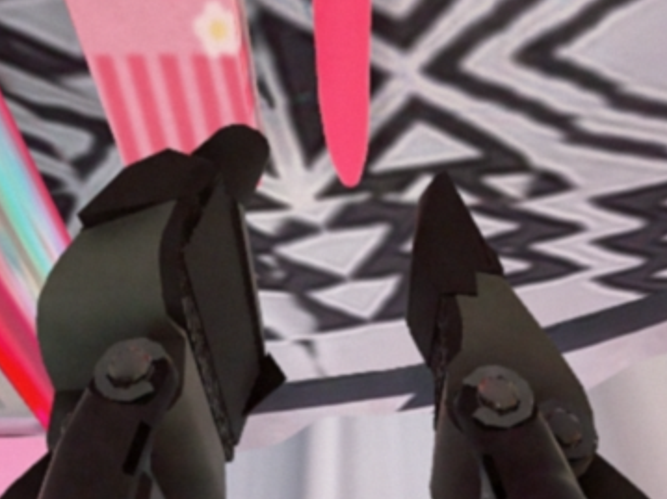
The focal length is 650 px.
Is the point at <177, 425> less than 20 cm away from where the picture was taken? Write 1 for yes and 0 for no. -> 1
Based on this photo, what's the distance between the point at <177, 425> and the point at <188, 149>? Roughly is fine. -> 12 cm
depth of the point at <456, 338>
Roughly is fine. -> 10 cm
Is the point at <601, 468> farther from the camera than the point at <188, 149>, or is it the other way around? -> The point at <188, 149>
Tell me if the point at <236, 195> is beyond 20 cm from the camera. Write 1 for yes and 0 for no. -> 0
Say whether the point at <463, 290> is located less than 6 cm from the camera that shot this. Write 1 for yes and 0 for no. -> 0
